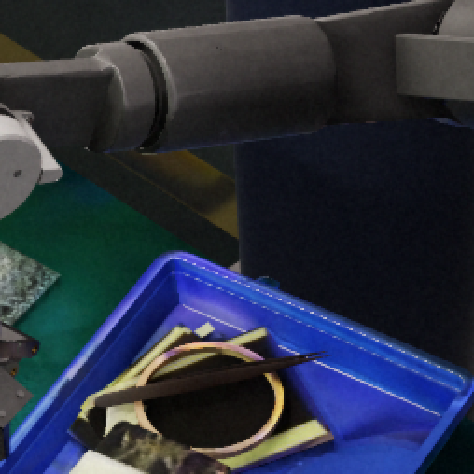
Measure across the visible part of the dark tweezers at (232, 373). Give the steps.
True span: about 13.7 cm
Edges: (95, 401), (330, 354)
Span in the image = sqrt((330 - 95)^2 + (401 - 354)^2) = 240 px
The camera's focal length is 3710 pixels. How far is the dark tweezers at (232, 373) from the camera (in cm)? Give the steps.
Depth = focal length * true span / span in the image = 3710 * 13.7 / 240 = 211.8 cm
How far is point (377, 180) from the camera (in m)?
2.60
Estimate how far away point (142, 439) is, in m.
2.06
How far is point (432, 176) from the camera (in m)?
2.61
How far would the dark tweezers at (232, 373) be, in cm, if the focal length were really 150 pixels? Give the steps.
Depth = focal length * true span / span in the image = 150 * 13.7 / 240 = 8.6 cm
